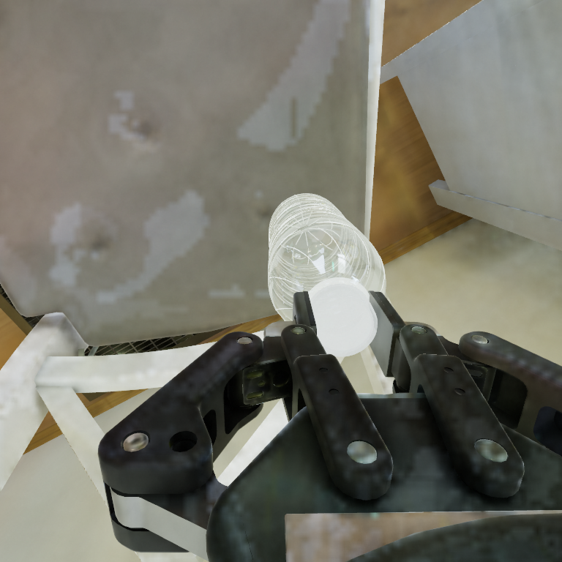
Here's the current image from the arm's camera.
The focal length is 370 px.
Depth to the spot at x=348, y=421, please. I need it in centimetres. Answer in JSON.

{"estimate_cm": 7.9}

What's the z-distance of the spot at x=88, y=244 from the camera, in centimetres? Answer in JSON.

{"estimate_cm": 35.9}

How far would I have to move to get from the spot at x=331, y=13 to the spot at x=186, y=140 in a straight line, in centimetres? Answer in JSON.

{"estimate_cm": 15.3}

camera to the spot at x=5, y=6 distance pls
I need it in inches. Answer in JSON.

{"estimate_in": 11.2}

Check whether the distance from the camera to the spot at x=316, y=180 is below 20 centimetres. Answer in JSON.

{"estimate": false}

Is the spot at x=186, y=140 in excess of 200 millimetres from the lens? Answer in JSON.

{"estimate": true}

